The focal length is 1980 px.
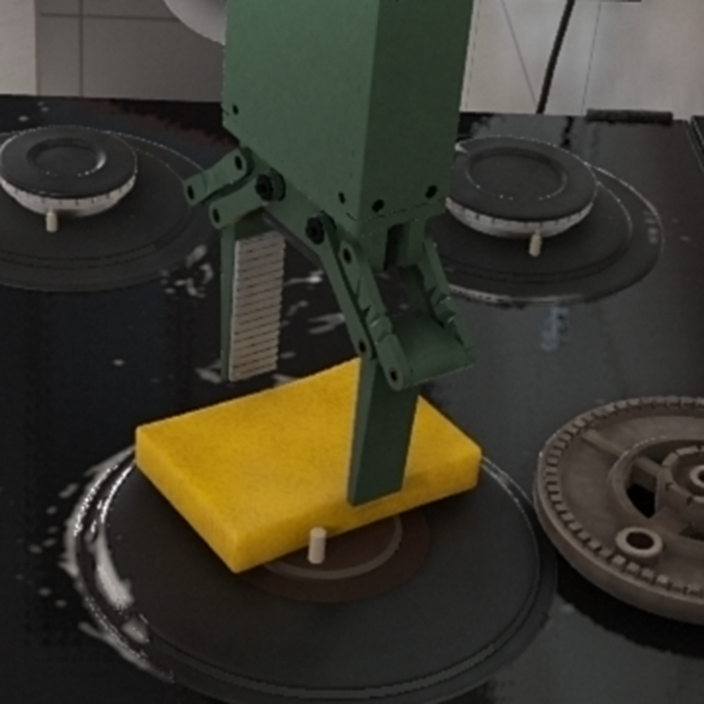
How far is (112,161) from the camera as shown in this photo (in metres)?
0.995

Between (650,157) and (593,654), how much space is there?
0.413 m

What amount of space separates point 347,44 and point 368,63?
0.013 metres

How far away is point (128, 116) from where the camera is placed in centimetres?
109.4

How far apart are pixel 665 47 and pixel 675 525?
0.527m

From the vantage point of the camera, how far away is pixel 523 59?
172.7 centimetres

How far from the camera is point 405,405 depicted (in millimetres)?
747

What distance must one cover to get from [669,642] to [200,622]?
0.184m

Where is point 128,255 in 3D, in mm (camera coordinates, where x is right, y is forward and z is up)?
(-109, 967, 47)

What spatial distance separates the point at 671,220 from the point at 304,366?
246 millimetres

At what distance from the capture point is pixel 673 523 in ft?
2.655

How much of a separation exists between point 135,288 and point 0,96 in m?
0.206

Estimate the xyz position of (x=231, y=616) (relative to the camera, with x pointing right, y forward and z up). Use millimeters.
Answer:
(-46, 748, -101)

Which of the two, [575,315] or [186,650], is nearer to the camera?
[186,650]

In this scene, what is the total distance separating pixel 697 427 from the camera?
0.874 m

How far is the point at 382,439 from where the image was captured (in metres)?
0.751

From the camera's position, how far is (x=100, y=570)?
773 mm

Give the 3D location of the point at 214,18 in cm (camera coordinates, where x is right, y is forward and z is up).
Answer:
(-14.3, 208.9, 34.5)

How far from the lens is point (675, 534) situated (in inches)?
31.48
